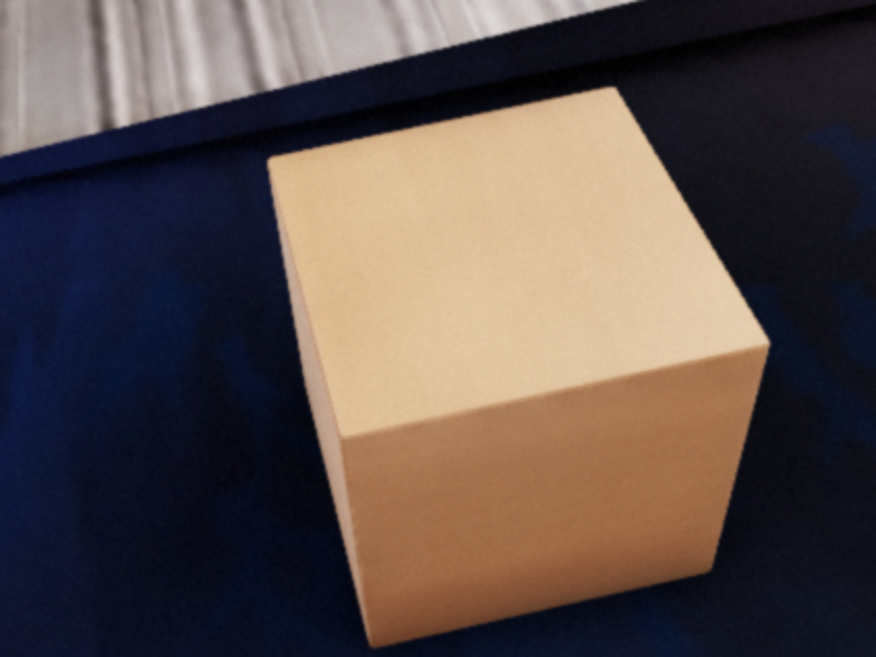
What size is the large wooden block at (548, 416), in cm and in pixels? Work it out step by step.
Actual size: about 8.2 cm
Edge pixels: (480, 114), (590, 598)
Size in the image = sqrt((590 - 480)^2 + (598 - 114)^2) = 496 px
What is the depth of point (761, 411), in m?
0.229
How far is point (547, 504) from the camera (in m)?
0.183
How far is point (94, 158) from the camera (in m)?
0.291
